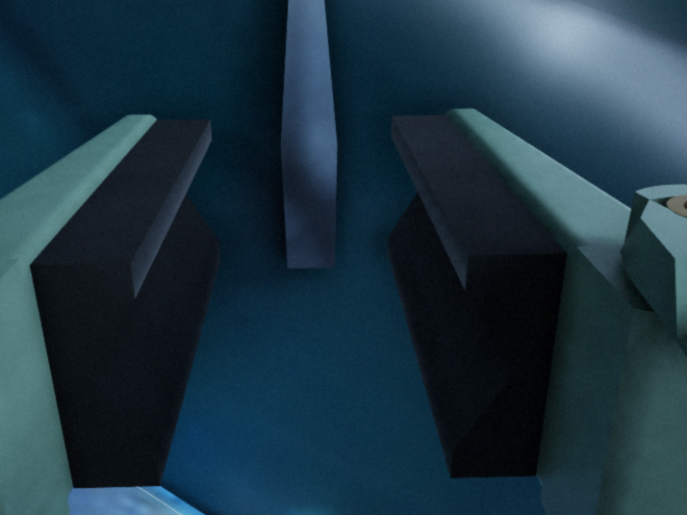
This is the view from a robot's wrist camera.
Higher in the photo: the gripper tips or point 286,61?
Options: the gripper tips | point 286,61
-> point 286,61
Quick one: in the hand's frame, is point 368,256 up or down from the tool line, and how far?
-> 18 mm down
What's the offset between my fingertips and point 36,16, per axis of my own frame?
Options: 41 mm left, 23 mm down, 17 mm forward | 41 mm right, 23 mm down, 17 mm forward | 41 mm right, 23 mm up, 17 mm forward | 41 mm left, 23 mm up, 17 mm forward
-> 41 mm left, 23 mm up, 17 mm forward
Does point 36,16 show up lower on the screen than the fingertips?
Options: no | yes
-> no
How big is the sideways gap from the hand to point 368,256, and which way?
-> 12 mm right
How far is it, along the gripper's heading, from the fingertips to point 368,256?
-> 17 mm
